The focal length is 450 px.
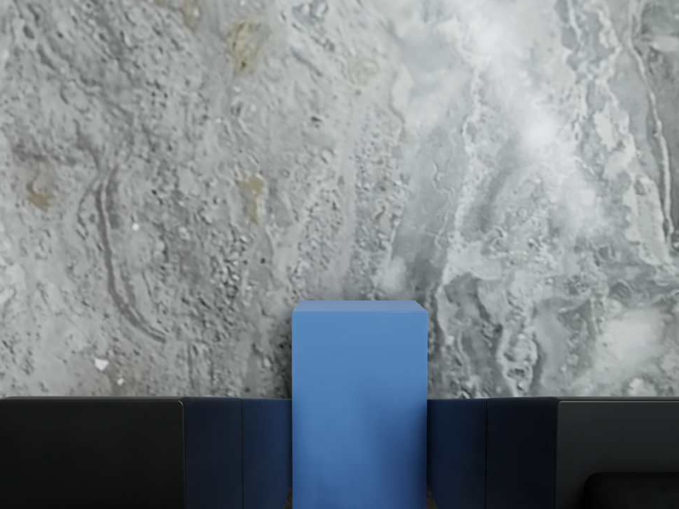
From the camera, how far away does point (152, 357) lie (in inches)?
5.23

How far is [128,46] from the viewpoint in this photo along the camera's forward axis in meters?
0.130

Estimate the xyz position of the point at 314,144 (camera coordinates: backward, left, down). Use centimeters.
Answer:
(-13.0, 0.7, -3.1)

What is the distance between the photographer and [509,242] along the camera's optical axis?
5.09 inches

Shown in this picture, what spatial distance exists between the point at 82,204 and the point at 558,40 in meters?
0.144

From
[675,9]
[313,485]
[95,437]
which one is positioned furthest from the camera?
[675,9]

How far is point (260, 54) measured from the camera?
12.9 cm

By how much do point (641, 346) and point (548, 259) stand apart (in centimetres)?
3.8

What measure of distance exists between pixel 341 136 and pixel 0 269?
10.7 centimetres

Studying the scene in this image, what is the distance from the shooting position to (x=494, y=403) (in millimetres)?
71

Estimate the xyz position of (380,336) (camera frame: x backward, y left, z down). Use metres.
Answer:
(-0.104, -0.010, 0.019)

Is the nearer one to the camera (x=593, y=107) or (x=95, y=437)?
(x=95, y=437)

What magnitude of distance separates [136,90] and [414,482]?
0.128 meters

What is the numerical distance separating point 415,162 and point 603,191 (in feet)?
0.179

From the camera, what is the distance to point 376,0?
0.420 feet

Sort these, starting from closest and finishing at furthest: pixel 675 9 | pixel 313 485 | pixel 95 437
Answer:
pixel 95 437 → pixel 313 485 → pixel 675 9

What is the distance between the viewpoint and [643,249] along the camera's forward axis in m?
0.129

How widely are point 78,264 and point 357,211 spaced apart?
8.3cm

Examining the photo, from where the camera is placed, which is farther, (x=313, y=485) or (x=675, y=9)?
(x=675, y=9)

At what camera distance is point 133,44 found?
0.130 metres

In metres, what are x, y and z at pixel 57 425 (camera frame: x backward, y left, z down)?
(-0.056, 0.035, 0.021)

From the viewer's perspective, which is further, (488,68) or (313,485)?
(488,68)

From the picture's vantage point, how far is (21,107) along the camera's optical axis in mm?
131
